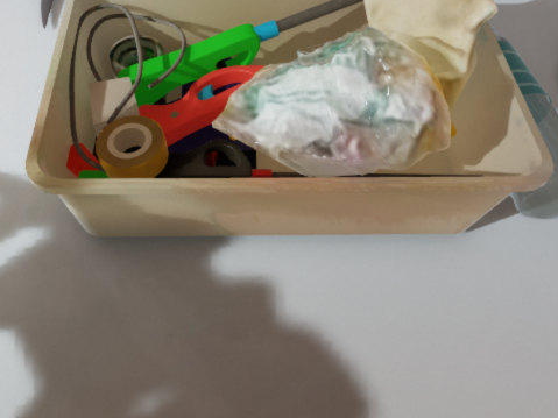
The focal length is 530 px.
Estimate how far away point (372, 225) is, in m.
0.357
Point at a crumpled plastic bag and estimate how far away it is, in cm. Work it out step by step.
Pixel: (385, 90)
Edges: (251, 146), (437, 78)
Size in pixels = √((437 - 251)² + (146 - 78)²) = 198 px
Actual size ≈ 10.9 cm
Distance = focal length · actual size / size in pixels = 530 · 10.9 / 198 = 29.2 cm
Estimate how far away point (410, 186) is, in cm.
29.7
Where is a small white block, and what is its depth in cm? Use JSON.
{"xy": [112, 94], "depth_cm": 36.1}
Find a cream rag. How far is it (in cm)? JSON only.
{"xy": [452, 15], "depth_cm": 33.6}
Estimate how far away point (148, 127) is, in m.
0.332
